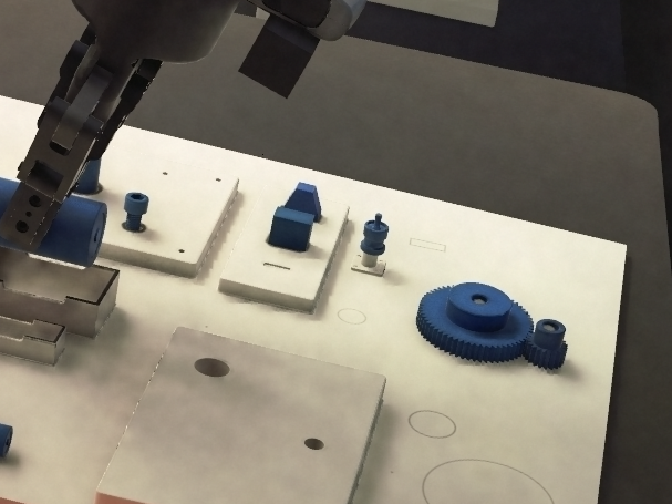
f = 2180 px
> Which sits further from the lens, the surface at [592, 265] or the surface at [231, 465]?
the surface at [592, 265]
> Length of the straight line joining the large blue gear at [450, 309] and the surface at [244, 78], in centimeters? A rough figure will do.
roughly 32 cm
> how about the surface at [131, 133], is it farther than 80 cm from the camera
yep
> Report the depth value at the blue block at [287, 232]. In centimeters, please. A rough figure will do.
roughly 117 cm
> Please give distance of the blue block at [287, 232] from the surface at [406, 471]. In centimeters, please. A rough figure will do.
roughly 20 cm
> the large blue gear at [450, 309] further from lens than the surface at [244, 78]
nope
